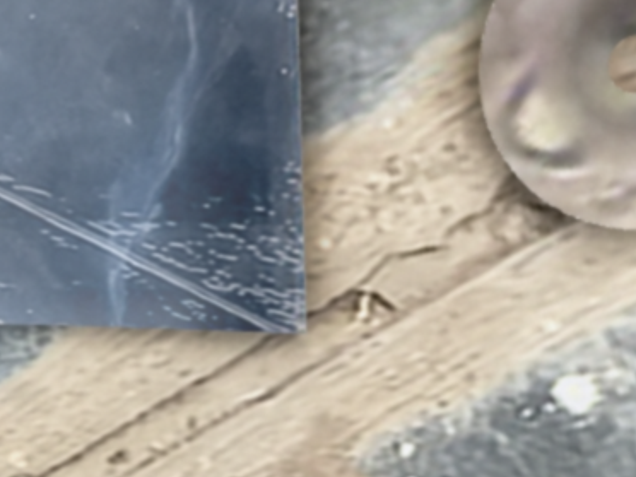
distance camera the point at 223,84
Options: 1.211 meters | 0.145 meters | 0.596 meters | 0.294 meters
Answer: 0.294 meters
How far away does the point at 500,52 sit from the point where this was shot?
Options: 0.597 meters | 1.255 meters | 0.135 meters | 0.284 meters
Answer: 0.284 meters
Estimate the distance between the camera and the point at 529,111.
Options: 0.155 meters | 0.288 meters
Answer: 0.288 meters
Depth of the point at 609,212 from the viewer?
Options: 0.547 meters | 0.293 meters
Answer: 0.293 meters
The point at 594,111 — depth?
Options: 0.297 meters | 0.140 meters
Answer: 0.297 meters
